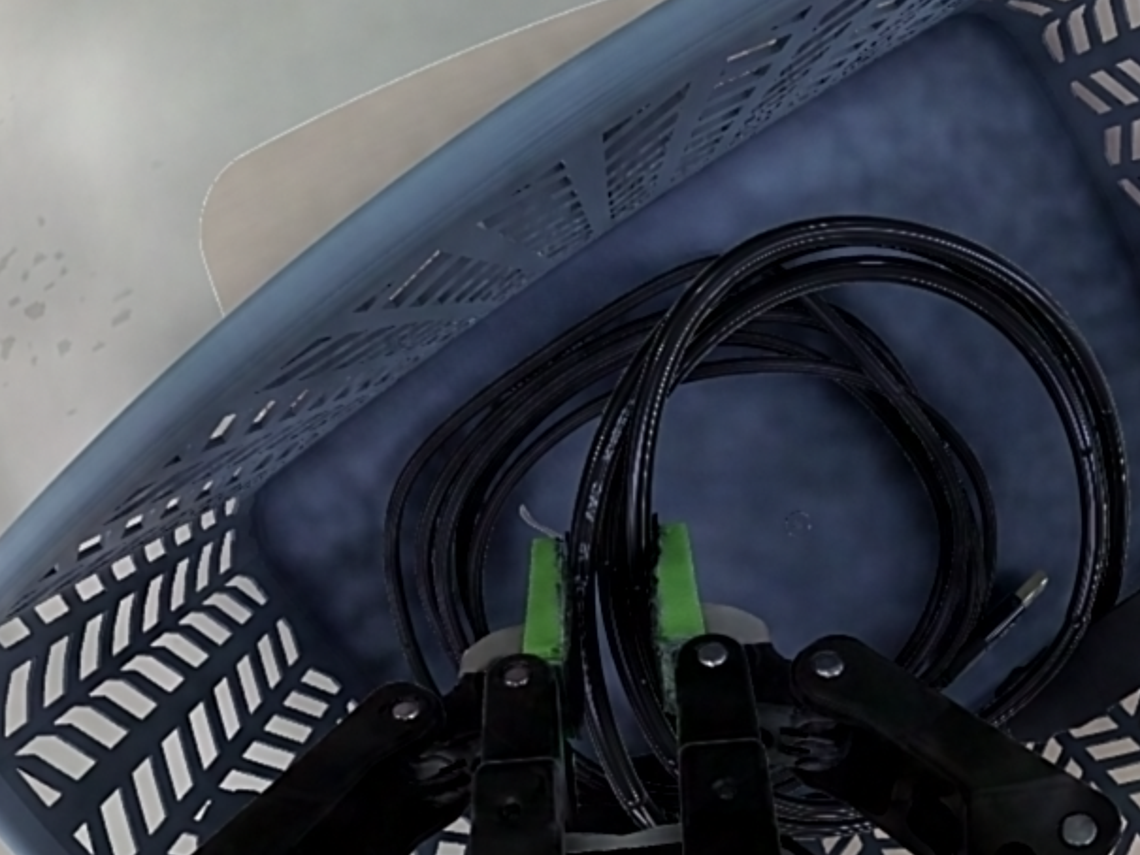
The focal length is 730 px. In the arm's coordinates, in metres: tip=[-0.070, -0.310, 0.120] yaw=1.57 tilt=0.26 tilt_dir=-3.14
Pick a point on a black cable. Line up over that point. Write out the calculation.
Black cable: pixel (524, 413)
Spot straight below the gripper: (609, 501)
Gap right in the image ≈ -0.017 m
Gap up in the image ≈ 0.032 m
Image right, in the arm's axes = (cos(yaw), sin(yaw)) = (cos(1.57), sin(1.57)) = (0.001, 1.000)
Image up, in the arm's axes = (-sin(yaw), cos(yaw)) = (-1.000, 0.001)
Move = gap right · image right + gap up · image up = -0.017 · (0.001, 1.000) + 0.032 · (-1.000, 0.001) = (-0.032, -0.017) m
Goal = tip + move = (-0.070, -0.310) + (-0.032, -0.017) = (-0.102, -0.327) m
Distance to move = √((-0.032)² + (-0.017)²) = 0.036 m
Lined up already (within 0.02 m)? 0.036 ≥ 0.02, so no
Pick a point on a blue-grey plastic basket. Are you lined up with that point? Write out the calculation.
Blue-grey plastic basket: pixel (701, 174)
Spot straight below the gripper: (609, 501)
Gap right in the image ≈ 0.036 m
Gap up in the image ≈ 0.088 m
Image right, in the arm's axes = (cos(yaw), sin(yaw)) = (cos(1.57), sin(1.57)) = (0.001, 1.000)
Image up, in the arm's axes = (-sin(yaw), cos(yaw)) = (-1.000, 0.001)
Move = gap right · image right + gap up · image up = 0.036 · (0.001, 1.000) + 0.088 · (-1.000, 0.001) = (-0.088, 0.036) m
Goal = tip + move = (-0.070, -0.310) + (-0.088, 0.036) = (-0.158, -0.274) m
Distance to move = √((-0.088)² + 0.036²) = 0.095 m
Lined up (within 0.02 m)? 0.095 ≥ 0.02, so no
